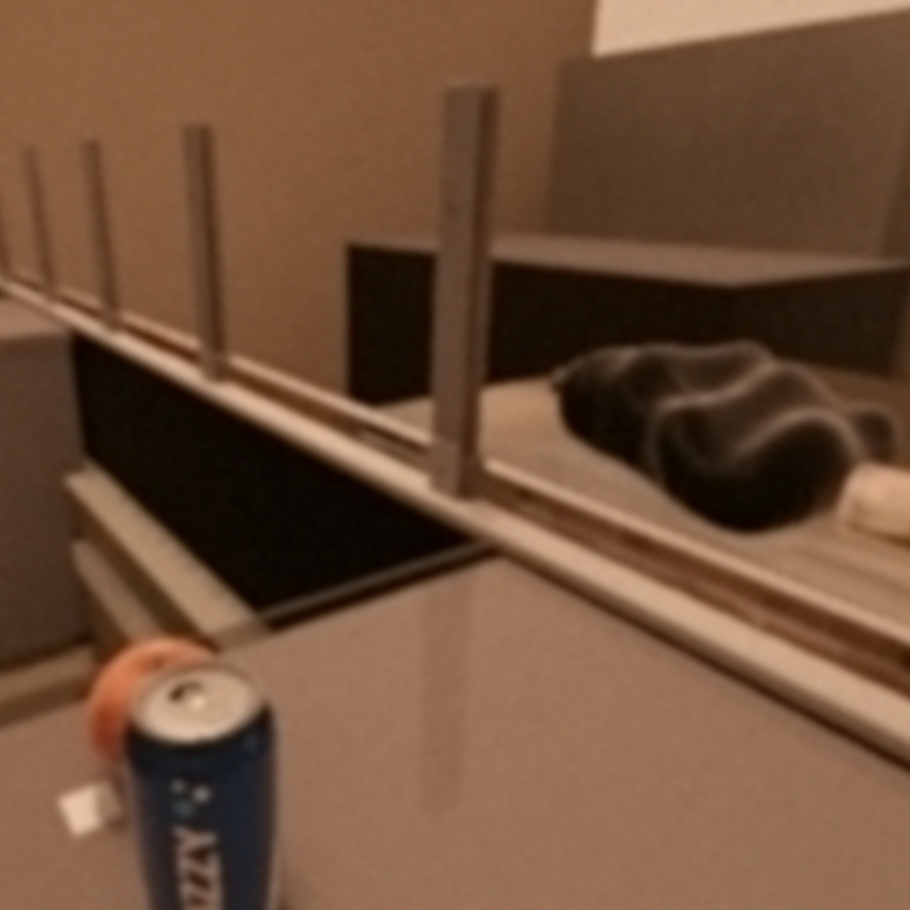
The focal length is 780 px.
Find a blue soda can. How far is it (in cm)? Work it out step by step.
Pixel: (215, 874)
Endpoints: (129, 813), (281, 802)
Span in the image = sqrt((281 - 129)^2 + (813 - 802)^2) = 152 px
Physical span: about 6.2 cm
Distance = focal length * physical span / span in the image = 780 * 6.2 / 152 = 31.8 cm
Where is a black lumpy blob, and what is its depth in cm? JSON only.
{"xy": [680, 419], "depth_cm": 78.1}
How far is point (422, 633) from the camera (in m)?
0.60
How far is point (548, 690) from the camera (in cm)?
53.0
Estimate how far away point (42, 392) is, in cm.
182.7
